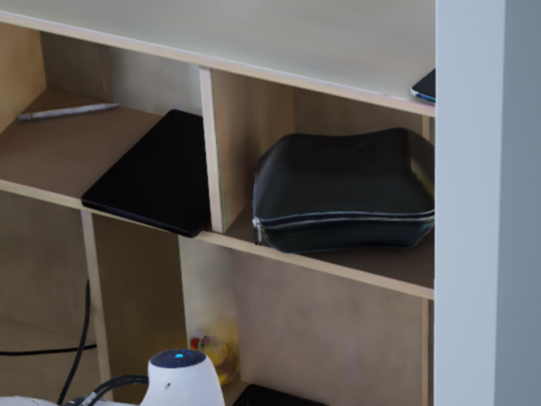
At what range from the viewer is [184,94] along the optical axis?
2.96m

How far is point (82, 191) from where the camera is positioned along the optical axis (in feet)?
9.15

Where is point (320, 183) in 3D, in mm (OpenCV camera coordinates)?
(63, -25, 2593)

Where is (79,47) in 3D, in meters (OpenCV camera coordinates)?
(-0.271, -0.221, 2.938)

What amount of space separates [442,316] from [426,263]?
5.268 feet

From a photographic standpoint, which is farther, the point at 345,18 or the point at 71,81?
the point at 71,81

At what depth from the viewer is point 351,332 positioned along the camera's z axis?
3016mm

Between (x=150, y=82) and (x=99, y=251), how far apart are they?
0.949 ft

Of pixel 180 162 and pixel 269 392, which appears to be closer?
pixel 180 162

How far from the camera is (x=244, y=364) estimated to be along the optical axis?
3153 millimetres

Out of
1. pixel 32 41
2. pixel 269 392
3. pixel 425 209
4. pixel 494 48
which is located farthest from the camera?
pixel 269 392

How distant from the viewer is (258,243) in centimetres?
267.9

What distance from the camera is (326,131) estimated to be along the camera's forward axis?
9.267ft

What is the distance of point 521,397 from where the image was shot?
109.5 centimetres

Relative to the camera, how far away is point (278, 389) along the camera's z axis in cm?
315.1

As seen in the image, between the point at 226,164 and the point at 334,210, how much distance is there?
0.540 feet

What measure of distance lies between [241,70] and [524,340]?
1.48m
